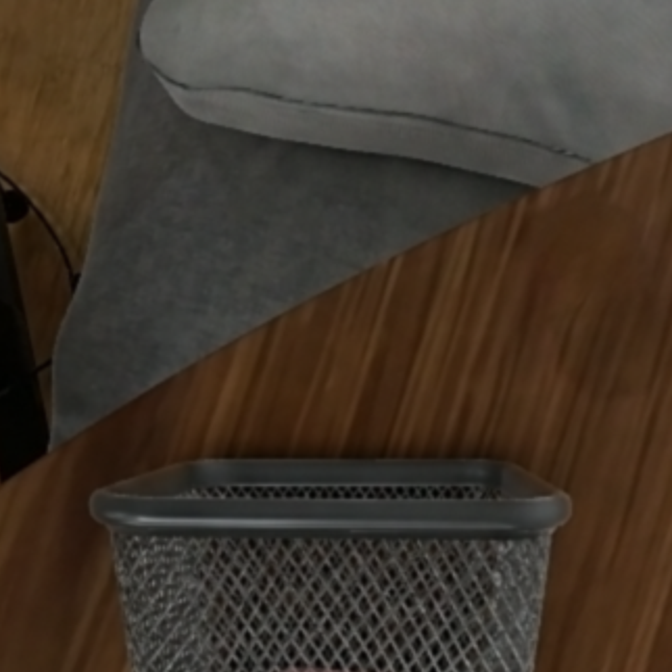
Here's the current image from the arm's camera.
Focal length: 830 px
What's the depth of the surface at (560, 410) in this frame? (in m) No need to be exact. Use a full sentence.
Seen from the camera, the surface at (560, 410) lies at a depth of 0.25m.
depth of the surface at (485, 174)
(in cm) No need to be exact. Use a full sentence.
Relative to the camera, the surface at (485, 174) sits at a depth of 79cm.
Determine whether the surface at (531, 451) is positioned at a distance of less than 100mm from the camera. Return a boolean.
False
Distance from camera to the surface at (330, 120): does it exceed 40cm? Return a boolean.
True
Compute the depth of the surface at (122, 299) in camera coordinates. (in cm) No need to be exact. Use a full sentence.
Looking through the camera, the surface at (122, 299) is about 83cm away.
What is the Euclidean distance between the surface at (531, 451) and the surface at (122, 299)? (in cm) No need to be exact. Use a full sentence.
The distance separating the surface at (531, 451) and the surface at (122, 299) is roughly 64cm.
